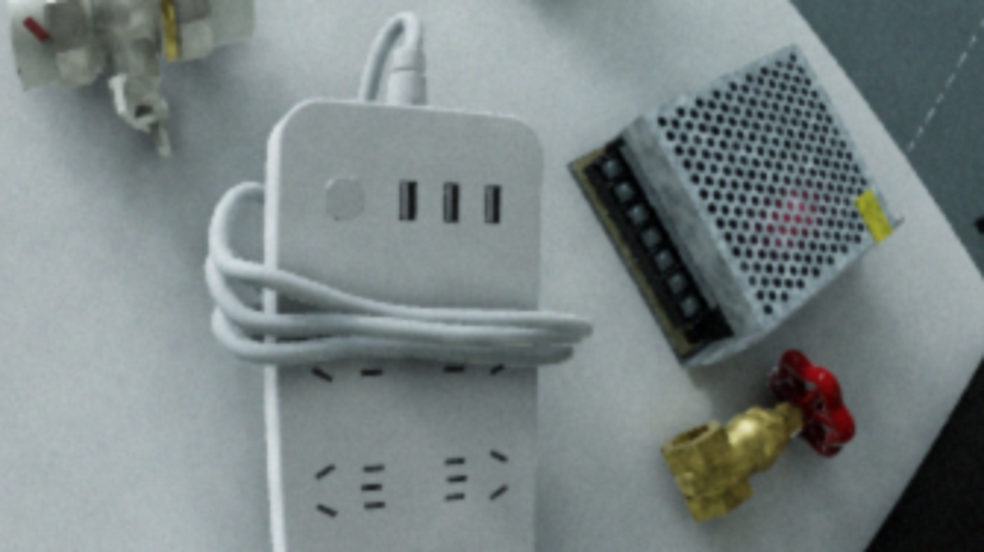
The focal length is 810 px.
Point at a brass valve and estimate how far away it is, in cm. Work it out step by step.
Position in the image: (718, 483)
Endpoints: (672, 476), (839, 388)
Span in pixels = sqrt((839 - 672)^2 + (476 - 388)^2) = 189 px
Physical span ≈ 7.7 cm
Distance = focal length * physical span / span in pixels = 810 * 7.7 / 189 = 33.0 cm
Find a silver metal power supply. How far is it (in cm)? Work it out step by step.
Position in the image: (744, 209)
Endpoints: (675, 99), (801, 308)
Span in pixels = sqrt((801 - 675)^2 + (308 - 99)^2) = 244 px
Physical span ≈ 10.0 cm
Distance = focal length * physical span / span in pixels = 810 * 10.0 / 244 = 33.2 cm
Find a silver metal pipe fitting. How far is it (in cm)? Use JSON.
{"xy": [127, 7], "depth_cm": 22.6}
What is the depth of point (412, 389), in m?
0.238
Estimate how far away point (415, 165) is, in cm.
23.3
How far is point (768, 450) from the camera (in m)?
0.316
